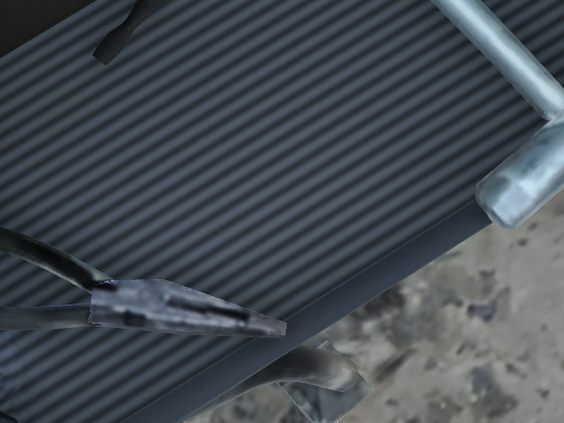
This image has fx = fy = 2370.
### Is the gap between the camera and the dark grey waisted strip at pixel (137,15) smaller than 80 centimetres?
no

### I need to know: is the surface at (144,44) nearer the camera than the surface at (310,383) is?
yes

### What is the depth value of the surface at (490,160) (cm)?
roughly 99.5 centimetres

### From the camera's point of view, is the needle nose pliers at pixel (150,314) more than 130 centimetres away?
no

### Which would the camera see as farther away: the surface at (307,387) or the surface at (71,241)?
the surface at (307,387)

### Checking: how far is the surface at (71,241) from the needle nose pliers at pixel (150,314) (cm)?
roughly 5.2 centimetres

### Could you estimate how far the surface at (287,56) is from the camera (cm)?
roughly 100.1 centimetres

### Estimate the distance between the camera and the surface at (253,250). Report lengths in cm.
roughly 98.4 centimetres

